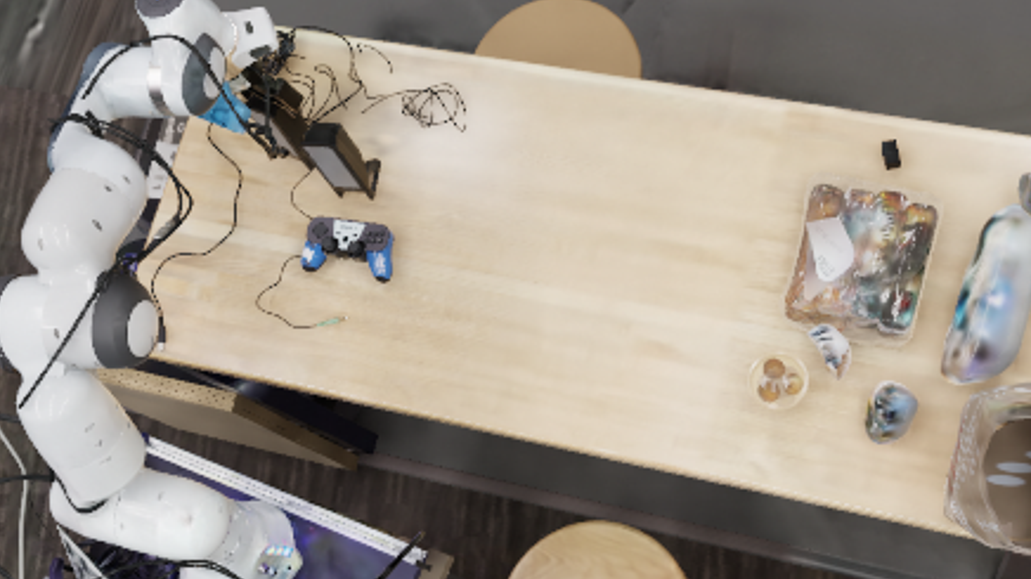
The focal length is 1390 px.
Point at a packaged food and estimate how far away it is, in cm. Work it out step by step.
Position in the image: (876, 254)
Endpoints: (832, 375), (879, 182)
Apparent span = √((879 - 832)² + (375 - 182)²) = 199 px
Real span ≈ 28.7 cm
Distance from the camera = focal length · real span / apparent span = 1390 · 28.7 / 199 = 200.5 cm
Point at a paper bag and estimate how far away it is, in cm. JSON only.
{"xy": [989, 469], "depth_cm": 192.0}
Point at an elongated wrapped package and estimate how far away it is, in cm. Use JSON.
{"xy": [1010, 272], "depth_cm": 190.9}
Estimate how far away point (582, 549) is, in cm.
232.1
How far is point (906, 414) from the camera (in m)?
1.892
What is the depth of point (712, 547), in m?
2.944
